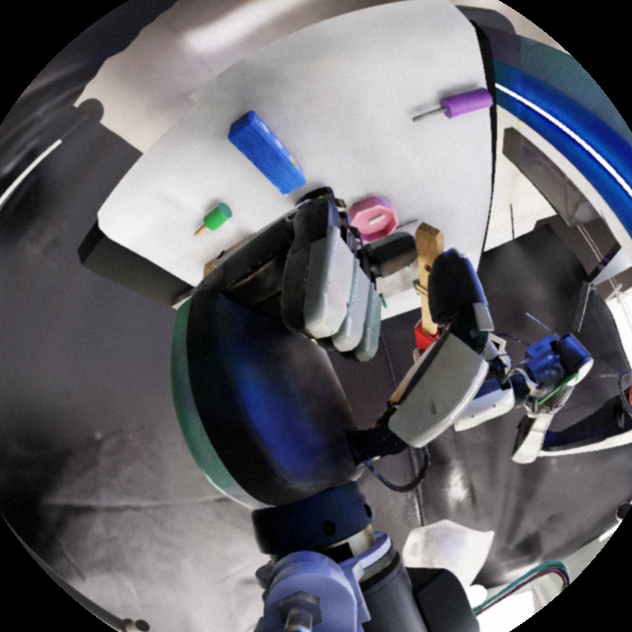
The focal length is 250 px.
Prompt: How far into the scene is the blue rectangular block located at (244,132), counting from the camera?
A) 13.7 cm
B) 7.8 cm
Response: A

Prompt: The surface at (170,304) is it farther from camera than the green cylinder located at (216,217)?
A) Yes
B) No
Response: A

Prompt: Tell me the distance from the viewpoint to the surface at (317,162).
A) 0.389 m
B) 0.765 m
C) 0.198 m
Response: C

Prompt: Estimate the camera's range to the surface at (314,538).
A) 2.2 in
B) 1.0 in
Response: A

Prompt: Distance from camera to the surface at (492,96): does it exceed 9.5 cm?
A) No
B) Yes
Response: B

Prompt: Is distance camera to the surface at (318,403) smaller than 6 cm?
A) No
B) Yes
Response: A

